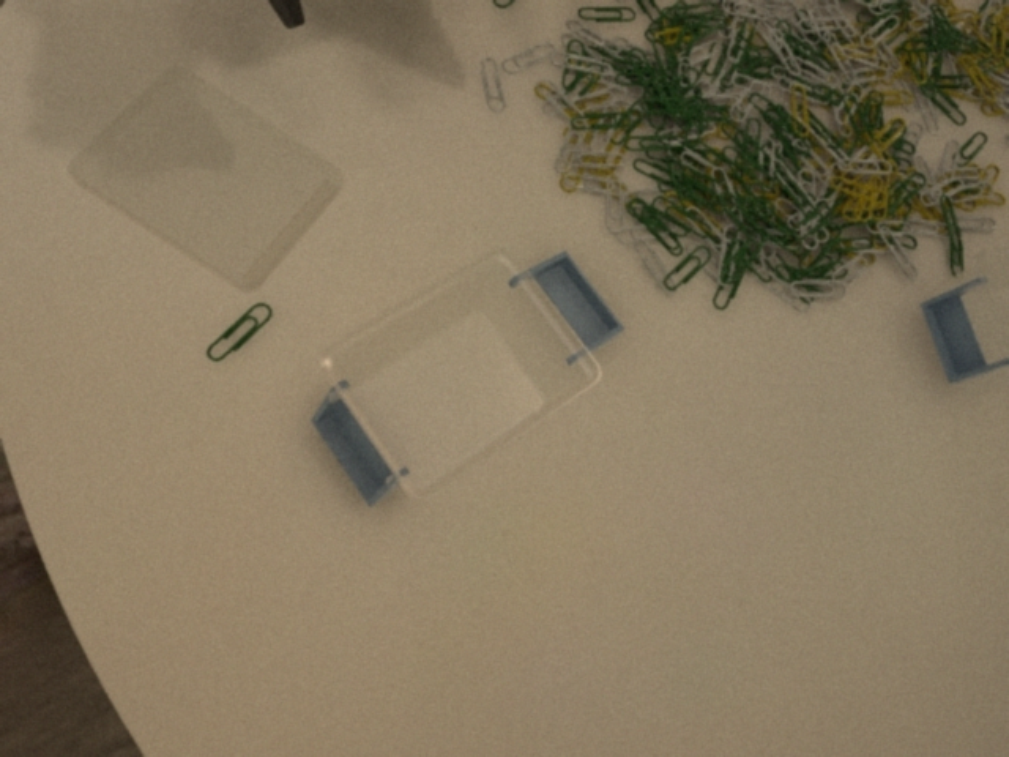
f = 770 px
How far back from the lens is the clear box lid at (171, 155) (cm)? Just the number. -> 30
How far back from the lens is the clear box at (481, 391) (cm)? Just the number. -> 30
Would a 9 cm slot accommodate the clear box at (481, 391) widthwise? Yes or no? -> yes
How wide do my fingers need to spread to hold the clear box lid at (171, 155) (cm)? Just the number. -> 9
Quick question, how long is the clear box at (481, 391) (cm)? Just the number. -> 11
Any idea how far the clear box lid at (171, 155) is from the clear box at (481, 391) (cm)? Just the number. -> 15
